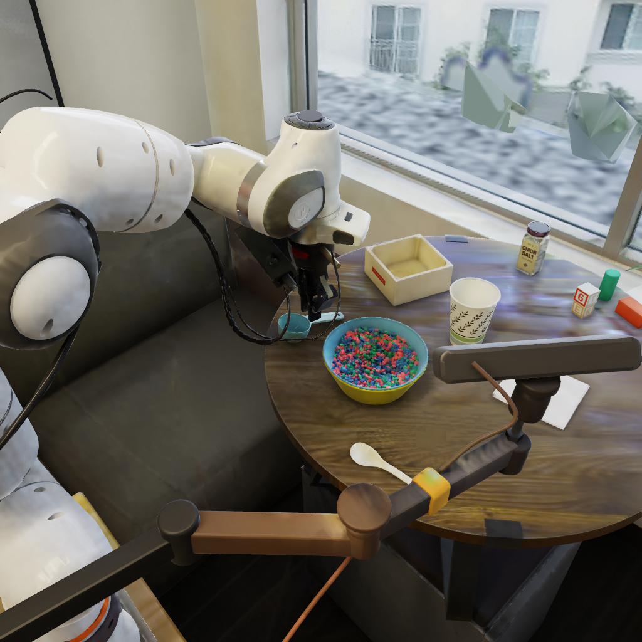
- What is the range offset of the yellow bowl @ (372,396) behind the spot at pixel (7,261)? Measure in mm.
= 559
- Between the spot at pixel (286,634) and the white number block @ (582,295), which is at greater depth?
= spot at pixel (286,634)
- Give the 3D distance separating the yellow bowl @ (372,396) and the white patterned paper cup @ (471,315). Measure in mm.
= 233
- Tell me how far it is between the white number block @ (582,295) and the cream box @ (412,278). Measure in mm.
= 322
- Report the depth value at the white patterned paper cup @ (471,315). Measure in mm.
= 1077
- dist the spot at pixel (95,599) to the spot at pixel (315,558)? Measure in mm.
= 1318
